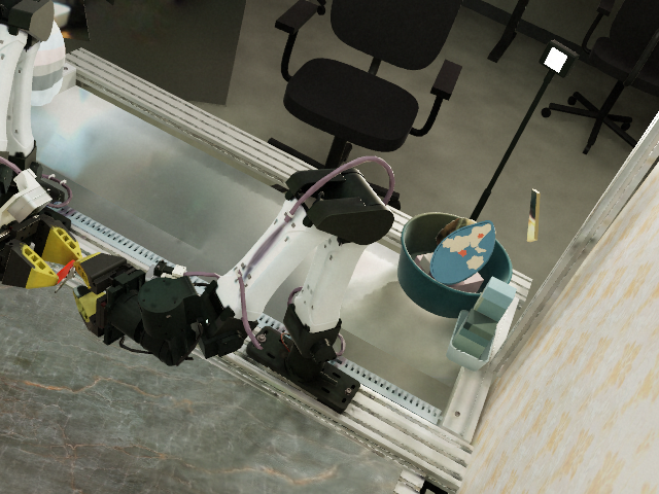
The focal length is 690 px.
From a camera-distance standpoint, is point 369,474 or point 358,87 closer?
point 369,474

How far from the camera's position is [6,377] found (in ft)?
3.42

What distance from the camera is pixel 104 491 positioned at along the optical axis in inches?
37.62

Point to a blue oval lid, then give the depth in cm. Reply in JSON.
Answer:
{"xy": [446, 265], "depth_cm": 133.5}

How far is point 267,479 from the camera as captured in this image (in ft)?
3.39

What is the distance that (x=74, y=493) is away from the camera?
3.094 ft

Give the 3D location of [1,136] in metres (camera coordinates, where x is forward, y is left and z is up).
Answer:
(1.022, 0.478, 0.161)

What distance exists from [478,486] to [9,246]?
72.1 centimetres

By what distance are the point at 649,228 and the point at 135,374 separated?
30.91 inches

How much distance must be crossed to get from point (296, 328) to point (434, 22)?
1821 mm

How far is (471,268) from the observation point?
131.6 centimetres

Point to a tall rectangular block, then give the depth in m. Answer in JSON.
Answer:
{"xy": [489, 306], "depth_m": 1.279}

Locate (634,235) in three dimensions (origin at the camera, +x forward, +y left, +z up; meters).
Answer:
(0.885, -0.399, 0.015)

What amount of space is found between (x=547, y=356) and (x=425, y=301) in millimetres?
423

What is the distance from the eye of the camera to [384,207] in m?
0.90

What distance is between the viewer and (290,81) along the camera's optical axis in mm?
2519

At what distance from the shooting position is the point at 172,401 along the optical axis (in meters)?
1.09

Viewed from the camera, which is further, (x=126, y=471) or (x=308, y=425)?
(x=308, y=425)

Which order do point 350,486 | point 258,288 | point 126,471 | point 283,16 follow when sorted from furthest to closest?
1. point 283,16
2. point 350,486
3. point 126,471
4. point 258,288
